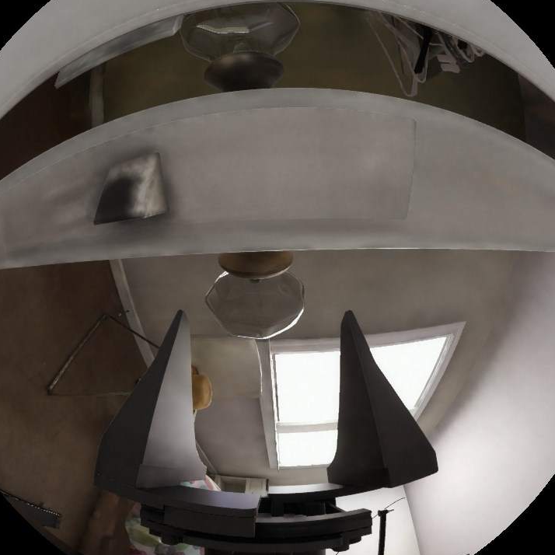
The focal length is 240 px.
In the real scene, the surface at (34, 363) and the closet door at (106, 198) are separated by 1.04m, point to point.
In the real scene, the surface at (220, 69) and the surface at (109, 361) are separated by 1.38m, point to point.
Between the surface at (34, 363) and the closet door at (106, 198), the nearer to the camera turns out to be the closet door at (106, 198).
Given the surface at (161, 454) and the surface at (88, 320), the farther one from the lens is the surface at (88, 320).
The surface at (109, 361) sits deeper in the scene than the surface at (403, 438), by 0.94m.
